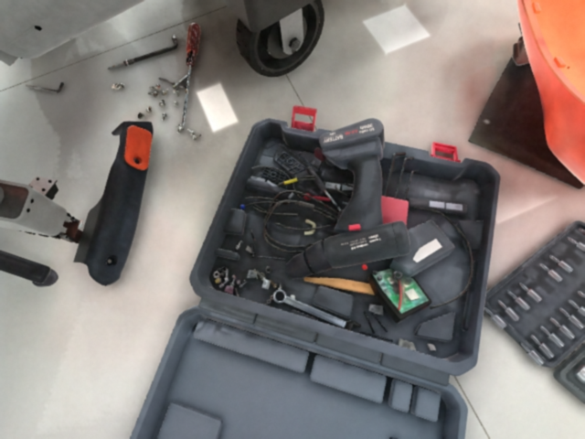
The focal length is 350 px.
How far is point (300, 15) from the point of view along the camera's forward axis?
0.58 meters

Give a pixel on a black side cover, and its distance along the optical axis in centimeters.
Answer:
(110, 212), 56.1 centimeters

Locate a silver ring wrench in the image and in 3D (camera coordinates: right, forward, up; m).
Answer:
[313,311], at (0.032, 0.526, -0.138)

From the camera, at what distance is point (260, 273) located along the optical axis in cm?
55.5

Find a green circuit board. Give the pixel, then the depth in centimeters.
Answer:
(411, 297), 49.7 centimeters

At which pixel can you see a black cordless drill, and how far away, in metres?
(357, 140), 0.527 metres

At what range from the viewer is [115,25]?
0.81 meters

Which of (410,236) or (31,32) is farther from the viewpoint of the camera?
(410,236)

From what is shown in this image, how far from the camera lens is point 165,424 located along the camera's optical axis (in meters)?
0.49

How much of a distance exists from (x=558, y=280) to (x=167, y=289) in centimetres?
59.3

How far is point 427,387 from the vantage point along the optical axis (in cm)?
47.1

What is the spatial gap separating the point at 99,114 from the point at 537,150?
0.83 metres

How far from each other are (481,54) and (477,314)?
519 mm

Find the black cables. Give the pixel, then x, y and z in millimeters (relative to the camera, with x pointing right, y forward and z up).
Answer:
(265, 235), at (-44, 569, -26)

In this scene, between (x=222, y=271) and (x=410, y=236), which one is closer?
(x=410, y=236)

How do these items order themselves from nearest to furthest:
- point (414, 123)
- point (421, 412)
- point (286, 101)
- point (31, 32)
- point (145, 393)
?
1. point (31, 32)
2. point (421, 412)
3. point (145, 393)
4. point (414, 123)
5. point (286, 101)

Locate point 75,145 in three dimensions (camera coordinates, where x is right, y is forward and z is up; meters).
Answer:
(-0.430, 0.695, 0.146)

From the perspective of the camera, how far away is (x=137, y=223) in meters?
0.60

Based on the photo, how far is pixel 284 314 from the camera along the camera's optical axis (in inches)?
19.48

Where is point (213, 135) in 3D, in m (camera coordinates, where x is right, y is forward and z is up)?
(-0.152, 0.676, 0.161)

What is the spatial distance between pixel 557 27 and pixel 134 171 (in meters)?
0.77

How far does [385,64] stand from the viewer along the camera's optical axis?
2.314ft
